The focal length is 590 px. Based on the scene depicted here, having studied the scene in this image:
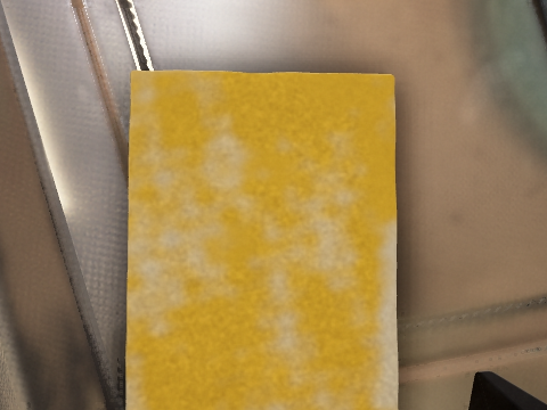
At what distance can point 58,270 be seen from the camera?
175 mm

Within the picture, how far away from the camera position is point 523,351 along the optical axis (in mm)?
184

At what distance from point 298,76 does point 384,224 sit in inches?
1.87

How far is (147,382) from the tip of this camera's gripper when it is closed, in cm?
5.4

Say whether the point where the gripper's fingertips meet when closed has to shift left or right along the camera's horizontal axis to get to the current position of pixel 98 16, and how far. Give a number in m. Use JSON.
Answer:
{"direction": "left", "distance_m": 0.047}

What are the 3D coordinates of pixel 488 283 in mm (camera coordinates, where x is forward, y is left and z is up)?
(183, -66, -24)

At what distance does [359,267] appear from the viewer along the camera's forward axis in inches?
6.40

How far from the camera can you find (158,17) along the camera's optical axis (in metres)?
0.18

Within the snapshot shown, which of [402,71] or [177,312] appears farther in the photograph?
[402,71]

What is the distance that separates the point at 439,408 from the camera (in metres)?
0.18

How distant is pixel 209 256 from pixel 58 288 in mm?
49

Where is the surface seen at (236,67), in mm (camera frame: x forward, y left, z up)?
(182, 11, 42)

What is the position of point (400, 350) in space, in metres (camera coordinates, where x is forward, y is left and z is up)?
(0.182, -0.039, -0.045)

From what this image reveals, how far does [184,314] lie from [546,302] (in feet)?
0.37

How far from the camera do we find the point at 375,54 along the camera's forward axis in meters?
0.18

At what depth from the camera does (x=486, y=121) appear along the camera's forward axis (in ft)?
0.61

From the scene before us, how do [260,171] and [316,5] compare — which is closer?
[260,171]

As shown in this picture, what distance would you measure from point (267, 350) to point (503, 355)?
0.08 metres

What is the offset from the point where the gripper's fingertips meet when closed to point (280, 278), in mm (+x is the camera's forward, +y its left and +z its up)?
(49, -8, 20)

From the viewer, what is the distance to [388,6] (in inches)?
7.30

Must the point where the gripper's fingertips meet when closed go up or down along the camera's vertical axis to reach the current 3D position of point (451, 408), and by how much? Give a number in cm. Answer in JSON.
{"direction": "down", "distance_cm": 2.3}

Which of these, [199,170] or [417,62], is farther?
[417,62]

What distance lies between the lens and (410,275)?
0.18 metres

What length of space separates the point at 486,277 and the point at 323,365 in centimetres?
6.1

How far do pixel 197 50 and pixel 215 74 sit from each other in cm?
2.3
